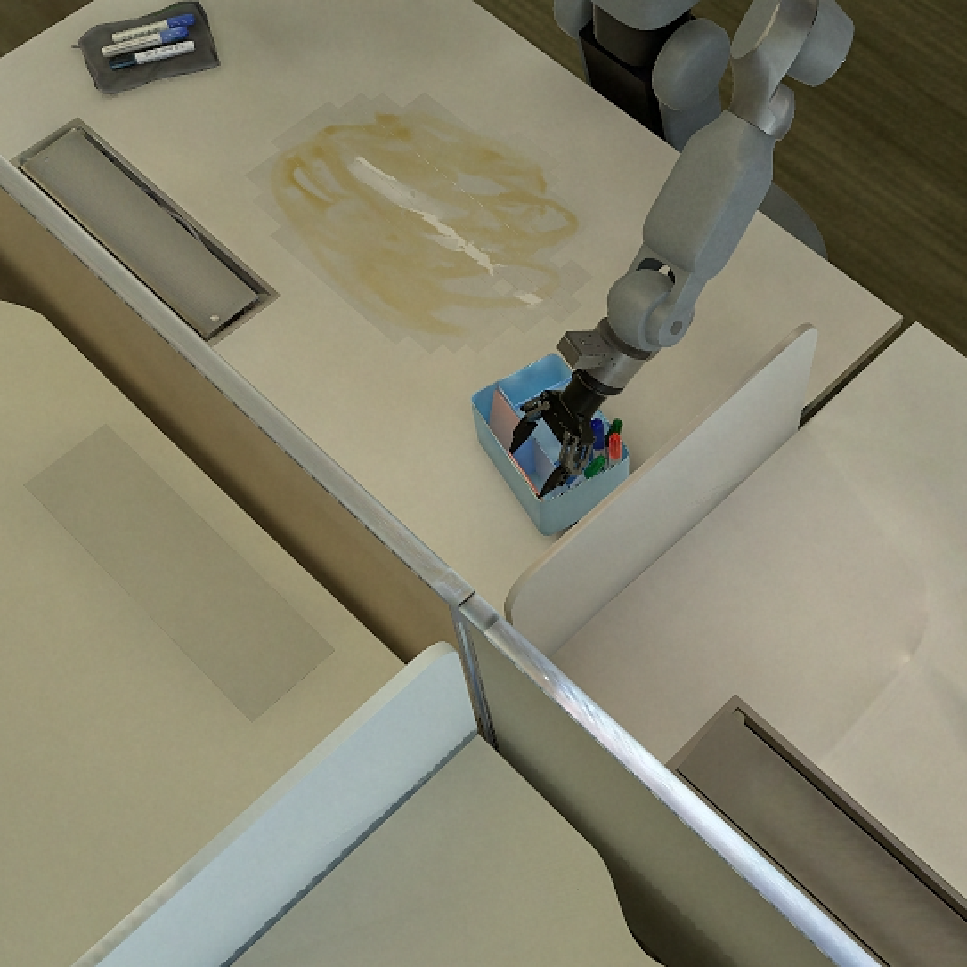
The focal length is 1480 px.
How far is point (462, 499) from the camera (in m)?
2.036
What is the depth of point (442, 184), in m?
2.298
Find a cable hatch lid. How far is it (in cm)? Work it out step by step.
Pixel: (195, 266)
Edge pixels: (116, 256), (161, 208)
Span in pixels = sqrt((161 - 116)^2 + (256 - 208)^2) = 66 px
Real span ≈ 10.3 cm
Depth = focal length * real span / span in pixels = 1480 * 10.3 / 66 = 231.0 cm
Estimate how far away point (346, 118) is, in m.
2.361
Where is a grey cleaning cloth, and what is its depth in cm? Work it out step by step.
Pixel: (89, 43)
Edge pixels: (87, 66), (210, 31)
Span in pixels = sqrt((210 - 87)^2 + (66 - 31)^2) = 128 px
Real span ≈ 20.4 cm
Depth = focal length * real span / span in pixels = 1480 * 20.4 / 128 = 235.9 cm
